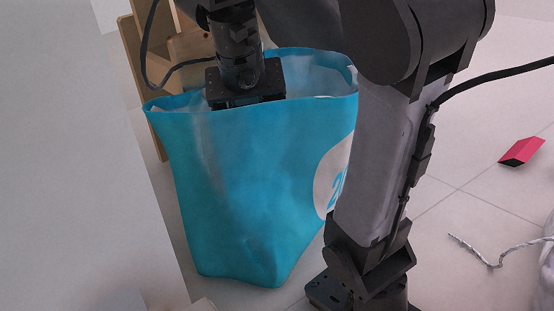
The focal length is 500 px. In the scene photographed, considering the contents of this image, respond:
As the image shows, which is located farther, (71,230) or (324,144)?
(324,144)

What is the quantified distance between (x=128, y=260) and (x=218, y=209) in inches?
5.03

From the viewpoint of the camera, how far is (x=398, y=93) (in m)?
0.364

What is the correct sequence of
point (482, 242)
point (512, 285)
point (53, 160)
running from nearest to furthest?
point (53, 160) < point (512, 285) < point (482, 242)

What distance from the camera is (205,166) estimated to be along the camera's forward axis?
62.4 centimetres

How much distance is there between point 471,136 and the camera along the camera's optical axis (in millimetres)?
928

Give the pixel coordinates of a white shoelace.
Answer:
(506,252)

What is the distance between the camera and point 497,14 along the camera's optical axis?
1.479m

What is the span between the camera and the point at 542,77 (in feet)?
3.579

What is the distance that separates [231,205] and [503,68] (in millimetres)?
836

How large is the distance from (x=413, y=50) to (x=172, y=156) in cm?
42.1

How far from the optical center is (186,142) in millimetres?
632

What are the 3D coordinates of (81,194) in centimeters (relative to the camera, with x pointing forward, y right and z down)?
(50.8, -19.9, 3.9)

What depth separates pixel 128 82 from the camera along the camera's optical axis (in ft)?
4.729

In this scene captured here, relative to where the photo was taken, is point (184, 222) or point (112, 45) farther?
point (112, 45)

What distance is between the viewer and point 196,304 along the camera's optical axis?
651mm

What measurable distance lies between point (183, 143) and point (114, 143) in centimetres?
13.5

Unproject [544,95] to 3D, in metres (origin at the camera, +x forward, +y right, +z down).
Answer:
(1.020, 0.549, -0.123)
